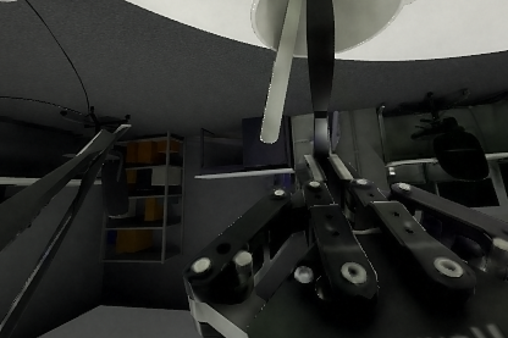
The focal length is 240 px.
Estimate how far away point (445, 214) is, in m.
0.099
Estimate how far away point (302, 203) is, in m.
0.116
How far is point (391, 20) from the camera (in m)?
0.149
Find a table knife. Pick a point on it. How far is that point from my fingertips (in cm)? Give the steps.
Where the fingertips would meet: at (319, 167), depth: about 16.6 cm
Table knife: at (324, 50), depth: about 14.8 cm
Forward = object depth - fingertip depth = 14.8 - 16.6 = -1.8 cm
Right of the fingertips: about 0.0 cm
Down from the fingertips: about -7.4 cm
Distance = sqrt(forward^2 + right^2 + down^2) = sqrt((-1.8)^2 + 0.0^2 + (-7.4)^2) = 7.6 cm
